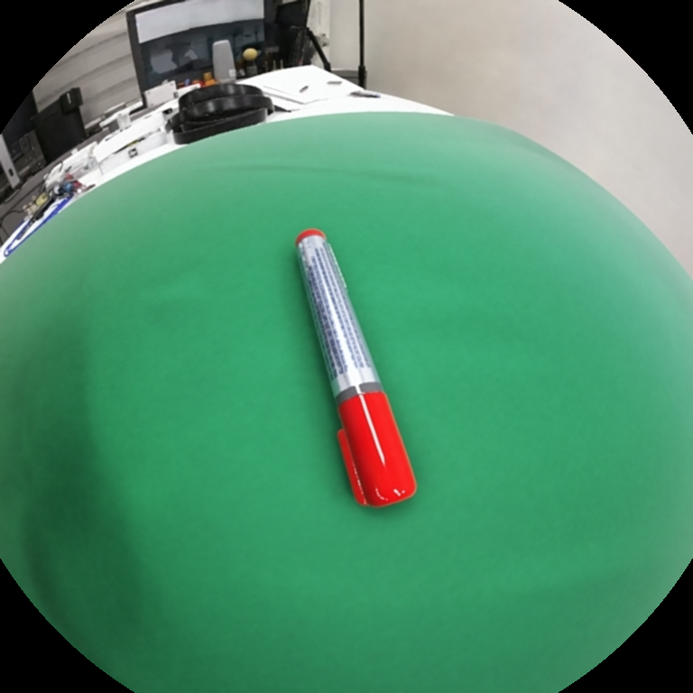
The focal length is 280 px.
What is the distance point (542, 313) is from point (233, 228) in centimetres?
20.0

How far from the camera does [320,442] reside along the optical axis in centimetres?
9.6

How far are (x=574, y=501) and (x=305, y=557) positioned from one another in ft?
0.37

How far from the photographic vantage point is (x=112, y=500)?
0.243 feet

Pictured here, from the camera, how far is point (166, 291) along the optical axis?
13.4cm

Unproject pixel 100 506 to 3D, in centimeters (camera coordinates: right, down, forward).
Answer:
(-10.4, 6.8, 7.1)

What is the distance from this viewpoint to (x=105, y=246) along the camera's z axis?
16.4 centimetres

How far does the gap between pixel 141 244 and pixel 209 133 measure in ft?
1.21

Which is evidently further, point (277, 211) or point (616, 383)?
point (277, 211)

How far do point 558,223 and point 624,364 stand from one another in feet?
0.52

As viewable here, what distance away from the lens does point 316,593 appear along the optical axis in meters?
0.07

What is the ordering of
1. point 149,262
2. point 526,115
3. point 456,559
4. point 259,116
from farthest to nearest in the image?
1. point 526,115
2. point 259,116
3. point 149,262
4. point 456,559

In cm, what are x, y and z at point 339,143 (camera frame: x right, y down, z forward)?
(-0.8, -23.4, 26.4)

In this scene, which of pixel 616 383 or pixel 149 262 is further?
pixel 149 262

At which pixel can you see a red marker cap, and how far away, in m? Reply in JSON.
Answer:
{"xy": [379, 465], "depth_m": 0.076}

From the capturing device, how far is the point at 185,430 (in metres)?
0.09

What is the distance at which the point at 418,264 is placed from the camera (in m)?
0.15

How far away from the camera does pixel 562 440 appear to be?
0.309 feet
